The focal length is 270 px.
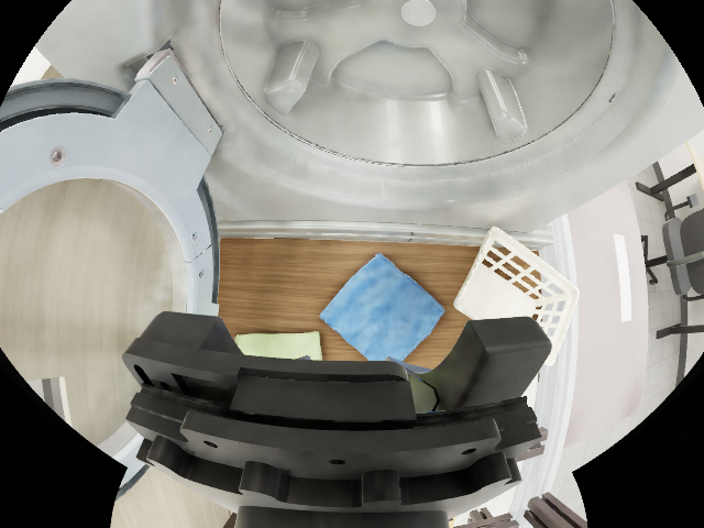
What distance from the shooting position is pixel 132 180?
8.9 centimetres

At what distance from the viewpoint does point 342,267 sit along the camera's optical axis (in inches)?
12.17

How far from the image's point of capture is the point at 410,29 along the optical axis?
143 mm

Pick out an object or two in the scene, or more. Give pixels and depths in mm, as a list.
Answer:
- cream plastic basket (495, 290): 301 mm
- blue cloth (371, 303): 294 mm

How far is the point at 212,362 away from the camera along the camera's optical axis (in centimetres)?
4.1

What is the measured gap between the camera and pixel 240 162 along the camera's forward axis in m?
0.166

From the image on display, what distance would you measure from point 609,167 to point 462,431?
21.4 cm

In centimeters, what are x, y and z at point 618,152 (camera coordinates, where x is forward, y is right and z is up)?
(10.0, 17.7, 7.4)

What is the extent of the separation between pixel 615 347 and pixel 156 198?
2.754ft

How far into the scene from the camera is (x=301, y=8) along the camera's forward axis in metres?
0.135

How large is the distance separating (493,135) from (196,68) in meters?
0.231

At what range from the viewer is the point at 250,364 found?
4.1 centimetres

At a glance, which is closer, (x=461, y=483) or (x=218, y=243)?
(x=461, y=483)

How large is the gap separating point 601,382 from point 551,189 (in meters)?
0.588

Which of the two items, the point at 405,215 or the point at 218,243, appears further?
the point at 405,215

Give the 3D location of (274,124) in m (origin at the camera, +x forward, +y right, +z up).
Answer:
(0.170, -0.056, 0.101)

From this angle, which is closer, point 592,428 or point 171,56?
point 171,56

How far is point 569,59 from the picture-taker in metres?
0.103
